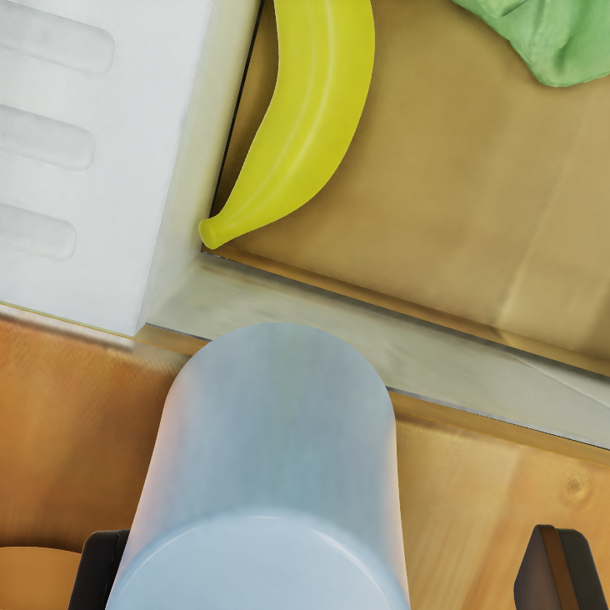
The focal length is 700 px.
**Question:** Which is closer to your fingertips, the cooking pot at pixel (26, 575) or the yellow banana at pixel (310, 140)?
**Answer:** cooking pot

**Question:** Which side of the fingers is pixel (88, 177) on, and how far over (inches)? Roughly is fine.
**Answer:** 2 to the left

**Question:** How far is pixel (88, 177) from where the picture was taken (inches)? Roughly is fine.
**Answer:** 5

